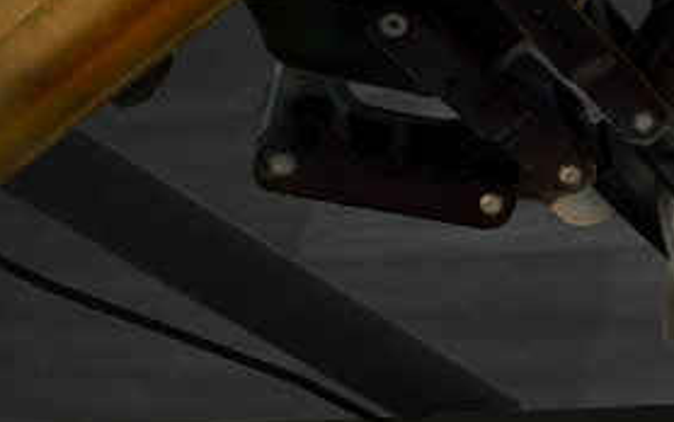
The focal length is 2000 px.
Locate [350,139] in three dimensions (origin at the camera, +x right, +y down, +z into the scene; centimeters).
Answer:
(0.3, -1.6, 44.3)

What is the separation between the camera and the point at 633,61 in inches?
17.34

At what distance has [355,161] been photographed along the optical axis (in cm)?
44.0

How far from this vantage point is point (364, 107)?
0.460 m

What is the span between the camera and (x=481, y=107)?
427mm

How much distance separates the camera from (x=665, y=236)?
0.438 metres

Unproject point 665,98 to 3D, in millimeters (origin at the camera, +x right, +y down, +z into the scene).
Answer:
(72, -25, 436)

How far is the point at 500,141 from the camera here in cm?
43.6

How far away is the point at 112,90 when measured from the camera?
332 mm

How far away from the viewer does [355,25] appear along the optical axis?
0.422 metres

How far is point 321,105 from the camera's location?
43.6 centimetres

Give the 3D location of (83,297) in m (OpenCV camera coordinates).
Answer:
(-0.097, 0.033, 0.772)

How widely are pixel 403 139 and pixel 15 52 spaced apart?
14.5cm
